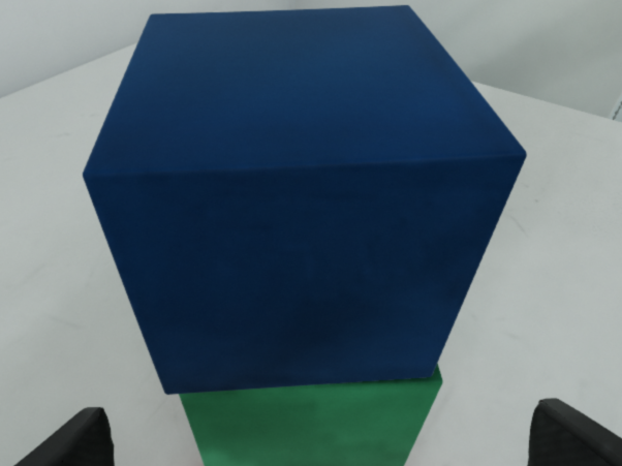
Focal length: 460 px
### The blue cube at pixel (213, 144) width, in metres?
0.05 metres

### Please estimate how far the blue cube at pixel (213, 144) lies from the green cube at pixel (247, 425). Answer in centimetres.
7 centimetres

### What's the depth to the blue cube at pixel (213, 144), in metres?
0.05 metres

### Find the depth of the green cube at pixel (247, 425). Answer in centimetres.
10 centimetres

